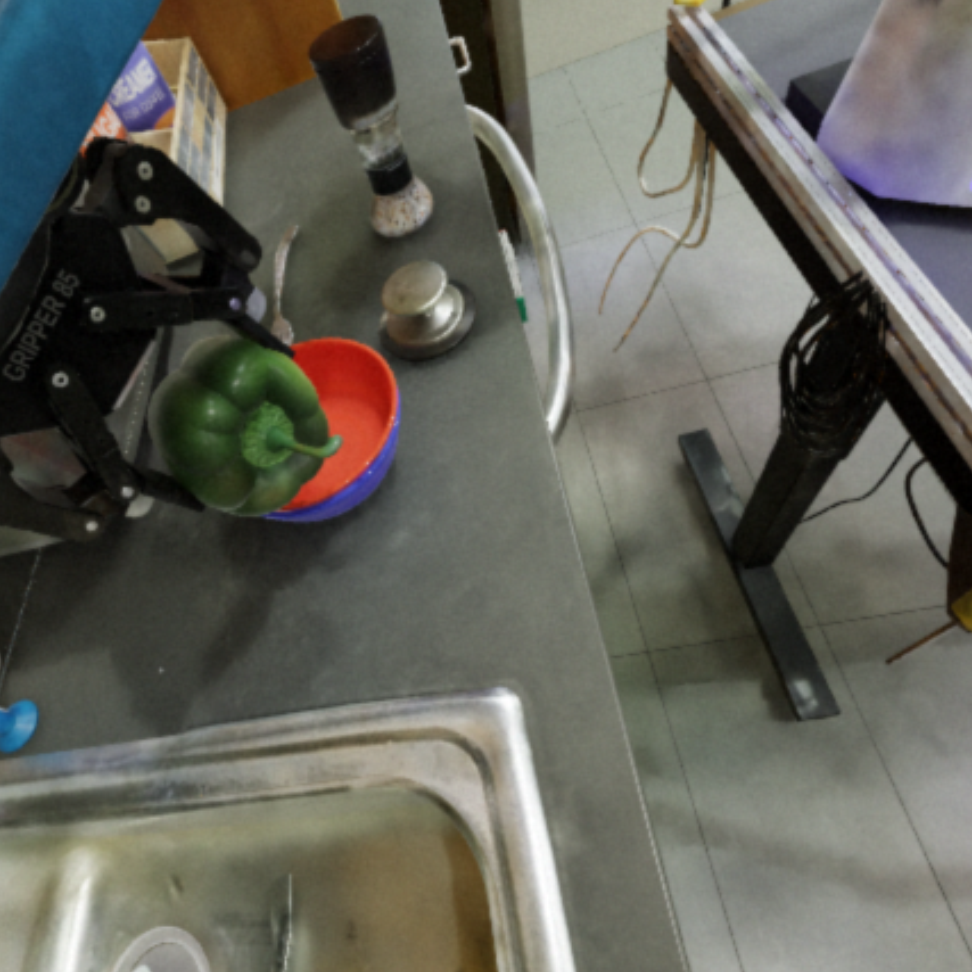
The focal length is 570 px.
[INFO] the pepper grinder @ <385, 174> range from camera: 19.0 in
[INFO] the green bell pepper @ <217, 449> grip opening: 3.1 in
[INFO] the green bell pepper @ <217, 449> distance to camera: 9.4 in
